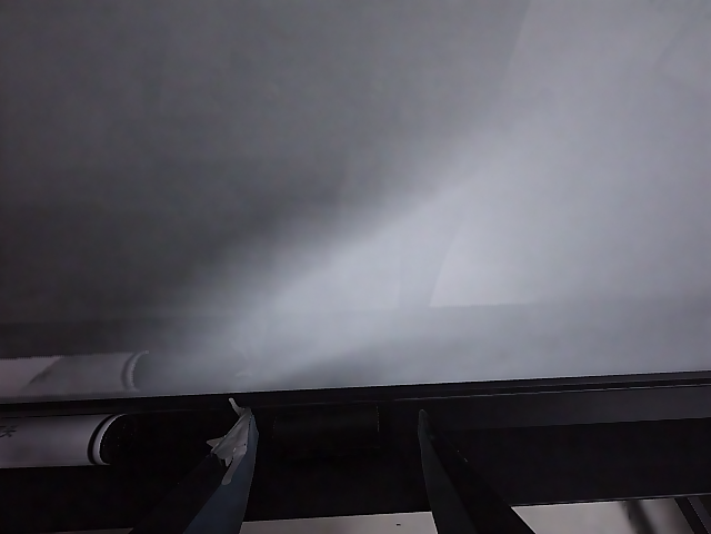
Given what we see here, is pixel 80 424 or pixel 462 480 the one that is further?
pixel 80 424

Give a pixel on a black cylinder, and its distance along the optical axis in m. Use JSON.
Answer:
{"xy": [303, 429], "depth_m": 0.096}

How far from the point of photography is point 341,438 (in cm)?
9.5

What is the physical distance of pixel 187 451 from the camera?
0.337 feet

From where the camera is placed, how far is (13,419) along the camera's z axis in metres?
0.099

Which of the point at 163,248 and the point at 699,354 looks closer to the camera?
the point at 163,248

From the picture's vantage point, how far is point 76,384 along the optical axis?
0.086 meters

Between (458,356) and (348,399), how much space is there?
4.8 cm

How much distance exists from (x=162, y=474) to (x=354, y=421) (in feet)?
0.227

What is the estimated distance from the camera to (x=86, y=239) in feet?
0.120

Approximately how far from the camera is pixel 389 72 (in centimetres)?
2.3

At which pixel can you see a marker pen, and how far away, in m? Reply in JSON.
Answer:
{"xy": [41, 442], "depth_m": 0.092}

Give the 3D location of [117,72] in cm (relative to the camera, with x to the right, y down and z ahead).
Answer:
(-1.9, -1.5, 2.2)

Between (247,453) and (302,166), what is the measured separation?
87 millimetres

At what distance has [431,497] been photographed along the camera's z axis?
0.263 ft

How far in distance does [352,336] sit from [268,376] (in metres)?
0.040

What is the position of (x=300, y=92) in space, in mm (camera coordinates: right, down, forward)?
(-5, -15, 24)

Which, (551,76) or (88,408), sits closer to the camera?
(551,76)

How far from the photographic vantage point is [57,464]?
0.092m
